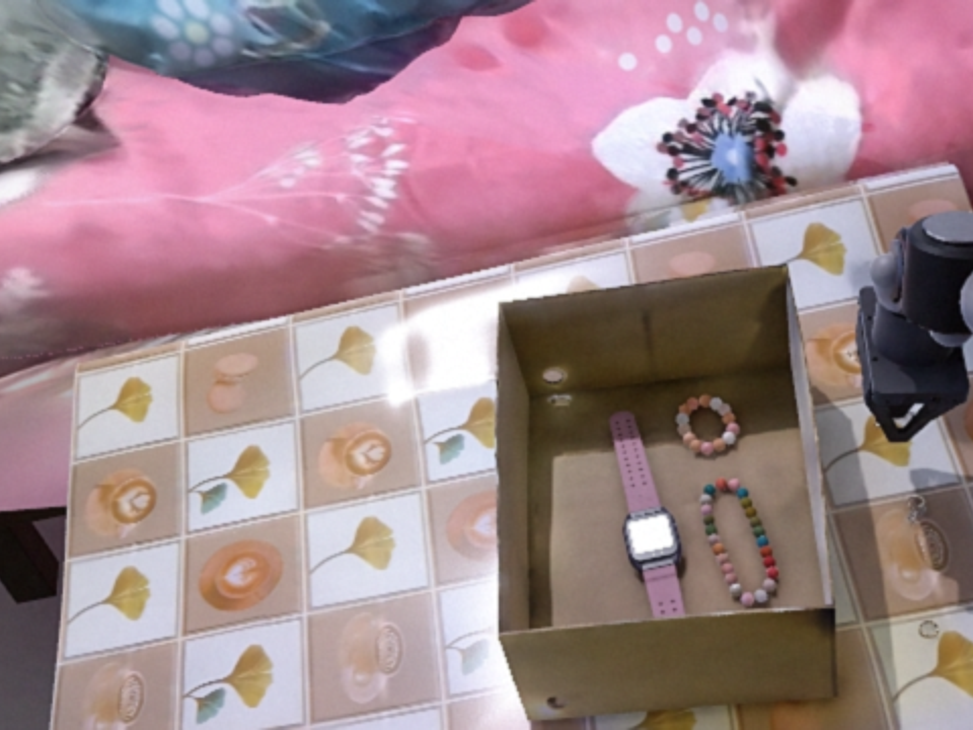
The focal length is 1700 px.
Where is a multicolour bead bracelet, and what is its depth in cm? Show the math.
Pixel: (755, 520)
Edges: (713, 551), (763, 531)
Apparent size = √((763 − 713)² + (551 − 531)²) = 54 px
Real size ≈ 4.1 cm
Depth = focal length × real size / apparent size = 1700 × 4.1 / 54 = 129.1 cm
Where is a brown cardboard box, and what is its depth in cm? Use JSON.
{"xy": [599, 647], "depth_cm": 114.4}
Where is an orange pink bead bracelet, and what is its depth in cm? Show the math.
Pixel: (726, 414)
Edges: (682, 435), (730, 411)
Apparent size = √((730 − 682)² + (435 − 411)²) = 54 px
Real size ≈ 4.4 cm
Depth = focal length × real size / apparent size = 1700 × 4.4 / 54 = 138.5 cm
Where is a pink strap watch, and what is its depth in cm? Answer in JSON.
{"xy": [653, 522], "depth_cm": 129.3}
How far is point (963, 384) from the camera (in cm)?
116.6
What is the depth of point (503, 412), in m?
1.298
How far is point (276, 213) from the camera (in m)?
1.584
